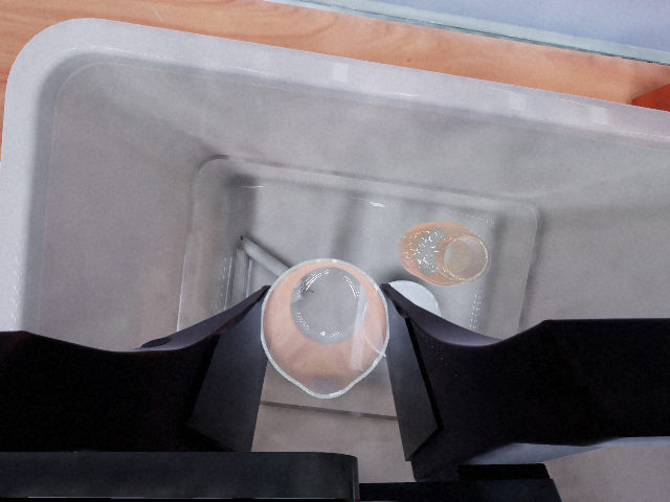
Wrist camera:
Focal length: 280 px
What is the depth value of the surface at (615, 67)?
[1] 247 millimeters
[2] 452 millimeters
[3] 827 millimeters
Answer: 1
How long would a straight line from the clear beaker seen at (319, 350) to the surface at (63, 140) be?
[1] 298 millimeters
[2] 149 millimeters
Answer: 2
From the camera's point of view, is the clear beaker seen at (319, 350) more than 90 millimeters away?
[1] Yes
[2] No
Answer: 1
